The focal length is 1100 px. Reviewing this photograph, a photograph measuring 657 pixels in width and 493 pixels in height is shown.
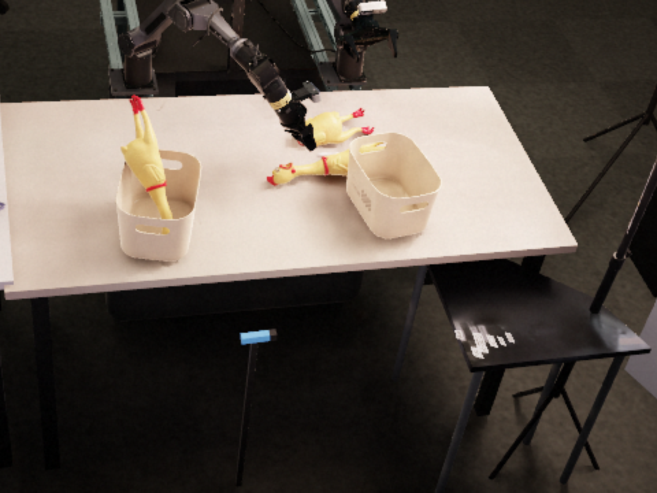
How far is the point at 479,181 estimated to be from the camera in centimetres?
292.7

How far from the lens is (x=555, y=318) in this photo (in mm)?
2779

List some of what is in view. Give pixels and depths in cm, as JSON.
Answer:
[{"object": "yellow rubber chicken", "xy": [330, 165], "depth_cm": 281.5}]

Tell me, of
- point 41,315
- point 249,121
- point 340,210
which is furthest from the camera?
point 249,121

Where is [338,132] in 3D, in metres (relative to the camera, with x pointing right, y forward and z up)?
(0.028, 2.936, 0.306)

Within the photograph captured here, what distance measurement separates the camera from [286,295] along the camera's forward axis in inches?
133.57

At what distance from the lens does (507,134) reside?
10.166ft

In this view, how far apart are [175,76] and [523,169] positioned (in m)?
1.032

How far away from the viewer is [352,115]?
3.021 m

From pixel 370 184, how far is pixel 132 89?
30.58 inches

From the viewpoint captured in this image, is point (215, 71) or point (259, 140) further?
point (215, 71)

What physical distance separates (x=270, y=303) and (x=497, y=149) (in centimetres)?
86.6

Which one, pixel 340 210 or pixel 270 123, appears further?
pixel 270 123

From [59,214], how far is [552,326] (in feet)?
4.082

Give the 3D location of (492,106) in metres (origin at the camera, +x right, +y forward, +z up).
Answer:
(0.478, 3.195, 0.410)

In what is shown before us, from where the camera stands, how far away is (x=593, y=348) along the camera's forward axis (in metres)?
2.717

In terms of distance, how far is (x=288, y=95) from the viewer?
266.0 centimetres

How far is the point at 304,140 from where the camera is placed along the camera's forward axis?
272.0cm
